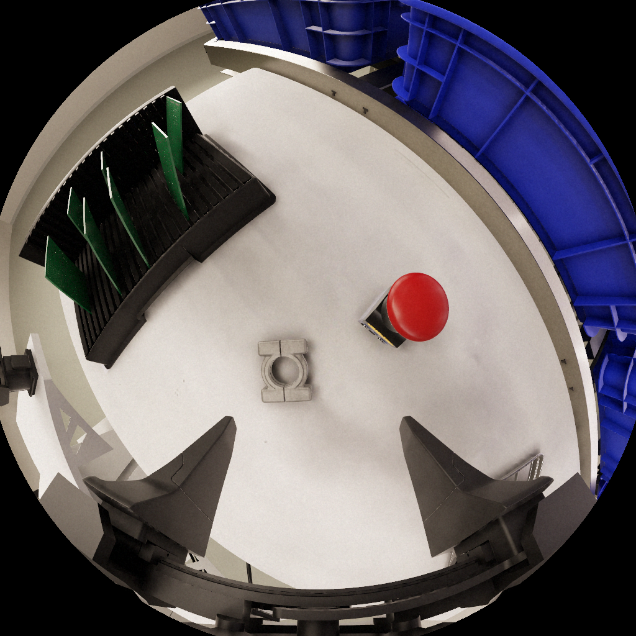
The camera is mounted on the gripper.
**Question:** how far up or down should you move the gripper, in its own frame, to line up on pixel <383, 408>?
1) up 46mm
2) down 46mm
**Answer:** 2

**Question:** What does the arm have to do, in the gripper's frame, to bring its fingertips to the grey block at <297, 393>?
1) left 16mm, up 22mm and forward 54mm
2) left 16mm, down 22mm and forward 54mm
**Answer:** 2

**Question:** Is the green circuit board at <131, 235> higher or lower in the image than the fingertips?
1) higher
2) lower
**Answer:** 1

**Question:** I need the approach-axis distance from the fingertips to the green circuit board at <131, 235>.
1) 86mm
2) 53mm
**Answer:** 2

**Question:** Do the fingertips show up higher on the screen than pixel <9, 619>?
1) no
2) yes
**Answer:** 2

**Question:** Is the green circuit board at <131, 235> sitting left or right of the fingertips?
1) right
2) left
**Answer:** 2

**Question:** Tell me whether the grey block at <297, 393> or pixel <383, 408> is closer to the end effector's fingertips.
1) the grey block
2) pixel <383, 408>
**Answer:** 1

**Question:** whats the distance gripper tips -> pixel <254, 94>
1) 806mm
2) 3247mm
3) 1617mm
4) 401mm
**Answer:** 4

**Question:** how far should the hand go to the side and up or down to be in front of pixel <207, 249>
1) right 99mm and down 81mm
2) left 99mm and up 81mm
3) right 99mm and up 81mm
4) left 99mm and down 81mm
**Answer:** 2

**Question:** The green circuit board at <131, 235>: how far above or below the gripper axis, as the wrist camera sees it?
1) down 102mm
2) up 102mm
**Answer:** 2

